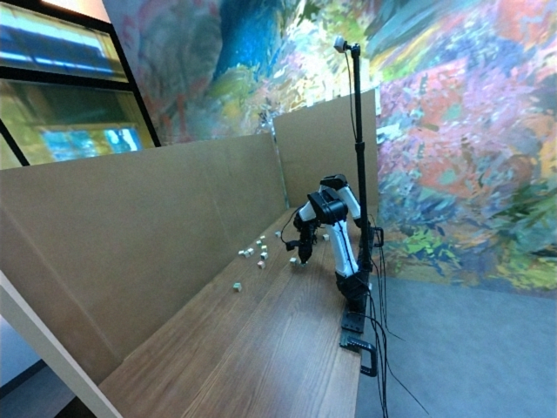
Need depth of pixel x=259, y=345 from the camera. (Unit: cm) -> 67
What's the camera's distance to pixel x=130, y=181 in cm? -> 77
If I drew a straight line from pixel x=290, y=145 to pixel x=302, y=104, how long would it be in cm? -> 34
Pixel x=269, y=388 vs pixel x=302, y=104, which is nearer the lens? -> pixel x=269, y=388
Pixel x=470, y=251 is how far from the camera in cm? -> 140
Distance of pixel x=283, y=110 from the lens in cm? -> 161
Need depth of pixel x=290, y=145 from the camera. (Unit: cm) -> 169
